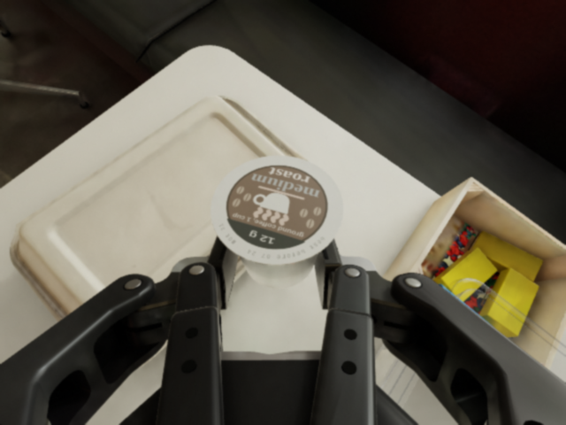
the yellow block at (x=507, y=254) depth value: 31.2 centimeters.
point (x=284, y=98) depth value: 38.1 centimeters.
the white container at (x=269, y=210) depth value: 11.1 centimeters.
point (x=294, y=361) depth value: 7.1 centimeters.
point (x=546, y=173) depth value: 73.3 centimeters.
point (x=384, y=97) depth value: 75.6 centimeters.
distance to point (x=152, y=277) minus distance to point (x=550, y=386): 14.9 centimeters.
